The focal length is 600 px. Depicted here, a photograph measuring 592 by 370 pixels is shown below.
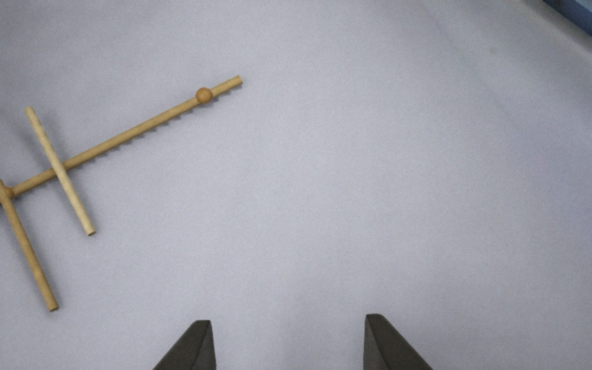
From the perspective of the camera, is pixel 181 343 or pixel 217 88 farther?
pixel 217 88

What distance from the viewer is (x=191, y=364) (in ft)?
0.299

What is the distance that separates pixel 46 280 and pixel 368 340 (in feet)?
0.294

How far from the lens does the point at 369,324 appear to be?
106mm

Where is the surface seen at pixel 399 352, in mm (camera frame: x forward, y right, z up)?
(93, 16, -26)

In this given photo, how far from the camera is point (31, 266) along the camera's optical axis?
6.11 inches

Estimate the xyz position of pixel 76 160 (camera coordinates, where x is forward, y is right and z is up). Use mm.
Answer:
(168, -61, 7)

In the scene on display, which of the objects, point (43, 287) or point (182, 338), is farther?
point (43, 287)

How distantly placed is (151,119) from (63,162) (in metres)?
0.027

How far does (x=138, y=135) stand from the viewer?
0.564 feet

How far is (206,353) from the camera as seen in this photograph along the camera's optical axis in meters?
0.103

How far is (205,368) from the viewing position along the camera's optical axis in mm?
102

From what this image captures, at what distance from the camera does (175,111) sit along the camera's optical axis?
0.173m

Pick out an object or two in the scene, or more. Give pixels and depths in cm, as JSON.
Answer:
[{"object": "thin wooden stick", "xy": [45, 144], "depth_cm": 16.6}]

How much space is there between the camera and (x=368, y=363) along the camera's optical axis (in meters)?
0.110

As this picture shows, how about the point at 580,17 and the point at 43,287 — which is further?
the point at 580,17

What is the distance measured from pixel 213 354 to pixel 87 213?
0.068m

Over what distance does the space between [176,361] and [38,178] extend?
3.73 inches
